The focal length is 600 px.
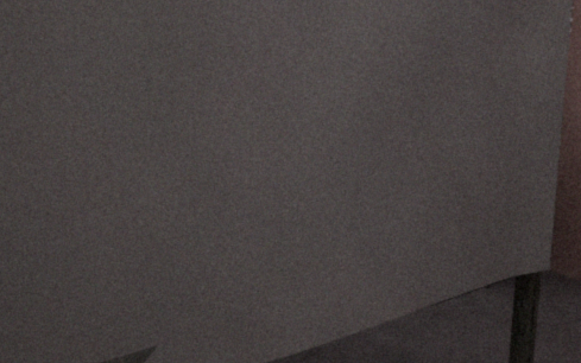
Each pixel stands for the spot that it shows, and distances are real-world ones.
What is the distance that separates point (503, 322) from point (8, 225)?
2.27 metres

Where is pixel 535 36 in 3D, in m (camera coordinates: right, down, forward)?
(0.480, -0.286, 1.146)

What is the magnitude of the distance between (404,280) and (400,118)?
294 millimetres

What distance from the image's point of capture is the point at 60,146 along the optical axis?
0.72 meters

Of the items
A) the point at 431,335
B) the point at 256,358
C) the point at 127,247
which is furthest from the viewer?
the point at 431,335

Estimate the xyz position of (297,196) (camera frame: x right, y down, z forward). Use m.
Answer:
(0.012, 0.022, 0.918)

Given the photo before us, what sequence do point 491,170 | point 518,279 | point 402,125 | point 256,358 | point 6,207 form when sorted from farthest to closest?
point 518,279 → point 491,170 → point 402,125 → point 256,358 → point 6,207

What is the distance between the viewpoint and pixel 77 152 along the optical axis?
0.73 metres

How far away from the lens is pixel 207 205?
2.738 ft

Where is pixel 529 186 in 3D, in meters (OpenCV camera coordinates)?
(0.497, 0.011, 1.221)

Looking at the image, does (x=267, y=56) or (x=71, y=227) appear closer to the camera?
(x=71, y=227)

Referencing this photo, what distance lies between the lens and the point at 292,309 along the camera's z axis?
94.6cm

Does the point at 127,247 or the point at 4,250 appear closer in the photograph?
the point at 4,250

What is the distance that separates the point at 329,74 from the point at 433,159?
0.902ft

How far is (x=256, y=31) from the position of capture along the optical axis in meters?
0.82

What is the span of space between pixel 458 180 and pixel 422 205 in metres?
0.10

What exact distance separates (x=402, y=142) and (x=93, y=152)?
1.645 feet

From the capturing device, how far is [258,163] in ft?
2.85

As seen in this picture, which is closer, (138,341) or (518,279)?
(138,341)

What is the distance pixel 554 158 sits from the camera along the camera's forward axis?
1229 mm

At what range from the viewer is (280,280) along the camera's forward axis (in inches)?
36.48

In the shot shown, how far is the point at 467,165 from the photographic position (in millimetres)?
1111

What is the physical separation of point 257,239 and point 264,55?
0.27 metres
